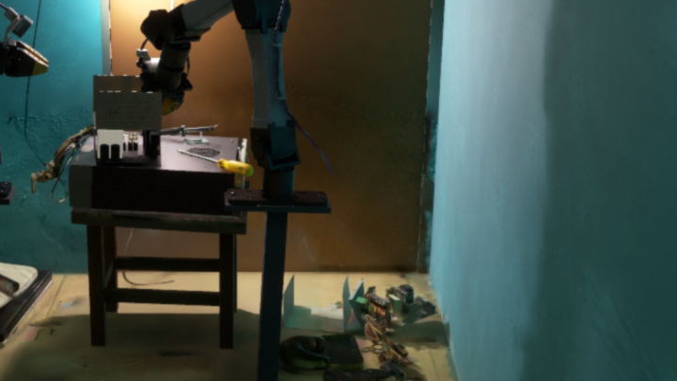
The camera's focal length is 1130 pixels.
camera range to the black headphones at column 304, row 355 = 2.5 meters
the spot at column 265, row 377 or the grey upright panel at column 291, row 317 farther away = The grey upright panel at column 291, row 317
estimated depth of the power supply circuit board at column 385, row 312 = 2.7 meters
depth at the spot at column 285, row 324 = 2.7 meters
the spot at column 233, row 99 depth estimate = 2.9 meters
